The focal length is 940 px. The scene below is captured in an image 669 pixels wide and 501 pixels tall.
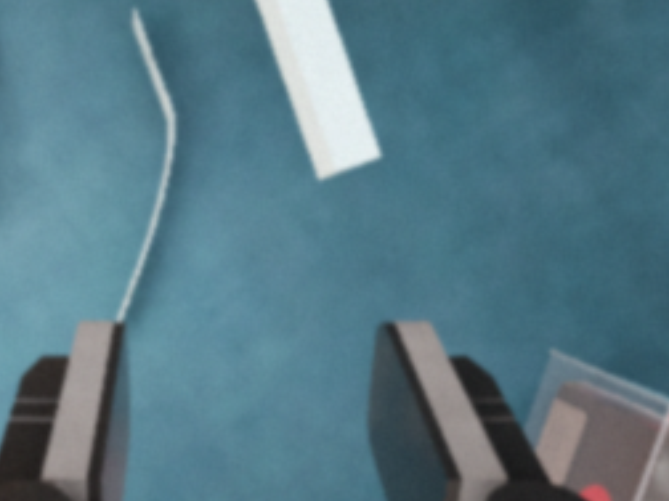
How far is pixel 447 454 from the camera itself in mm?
109

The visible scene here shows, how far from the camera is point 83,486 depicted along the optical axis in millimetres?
99

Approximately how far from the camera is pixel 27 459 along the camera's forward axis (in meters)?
0.107

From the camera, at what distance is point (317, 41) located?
0.145 metres

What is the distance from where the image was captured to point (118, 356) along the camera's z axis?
0.398 ft

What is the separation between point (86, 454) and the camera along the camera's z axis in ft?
0.337

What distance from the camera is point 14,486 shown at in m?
0.095

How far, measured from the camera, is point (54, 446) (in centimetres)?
10.3
